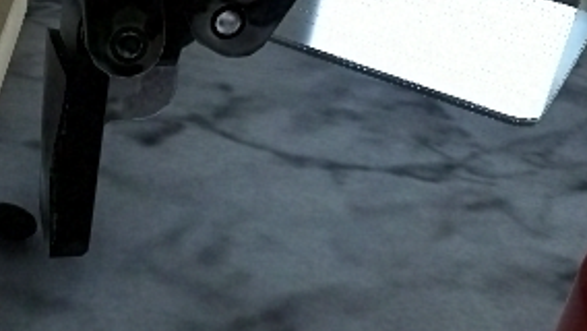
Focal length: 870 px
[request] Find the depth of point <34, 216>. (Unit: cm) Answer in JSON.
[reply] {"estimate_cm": 17.1}
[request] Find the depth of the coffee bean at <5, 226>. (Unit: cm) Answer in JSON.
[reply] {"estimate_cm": 16.0}
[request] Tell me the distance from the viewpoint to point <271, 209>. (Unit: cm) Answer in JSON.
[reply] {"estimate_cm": 18.8}
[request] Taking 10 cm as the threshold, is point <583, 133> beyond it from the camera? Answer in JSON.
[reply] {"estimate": true}
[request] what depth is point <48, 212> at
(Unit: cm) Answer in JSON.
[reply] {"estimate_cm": 14.9}
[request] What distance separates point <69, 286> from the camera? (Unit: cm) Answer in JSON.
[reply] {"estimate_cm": 15.4}
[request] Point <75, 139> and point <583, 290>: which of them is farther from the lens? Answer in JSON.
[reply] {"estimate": "point <75, 139>"}
